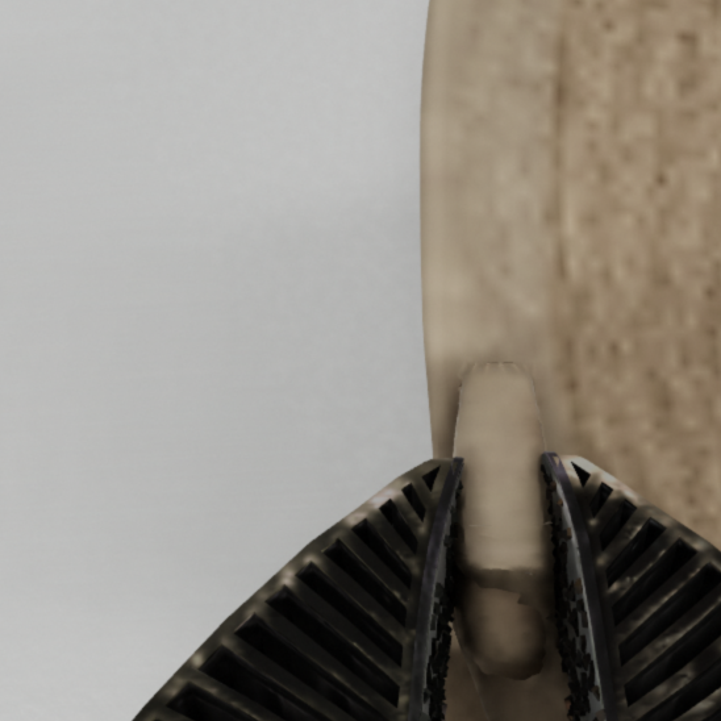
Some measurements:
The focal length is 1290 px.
Input: Farther one, the spot at column 163, row 188 or the spot at column 572, row 44?
(a) the spot at column 572, row 44
(b) the spot at column 163, row 188
Output: (b)
Input: Which is closer to the camera if you compare the spot at column 467, row 299 and the spot at column 96, row 53?
(a) the spot at column 467, row 299
(b) the spot at column 96, row 53
Output: (a)
Input: Would the spot at column 291, row 501 be more than 560 millimeters from the camera in this shot?
(a) No
(b) Yes
Output: (a)
Input: Roughly how far is the spot at column 96, row 53 from the spot at column 572, row 44 in the actual scene?
(a) 49 millimeters
(b) 108 millimeters
(c) 23 millimeters
(d) 10 millimeters
Output: (b)
Input: How far is the spot at column 163, row 188 from the spot at column 467, row 299?
(a) 103 millimeters
(b) 52 millimeters
(c) 144 millimeters
(d) 73 millimeters
Output: (a)
Input: So how far away from us is the spot at column 323, row 82 in this picture?
(a) 114 millimeters
(b) 232 millimeters
Output: (b)
Input: depth of the spot at column 119, row 613
(a) 239 millimeters
(b) 130 millimeters
Output: (a)
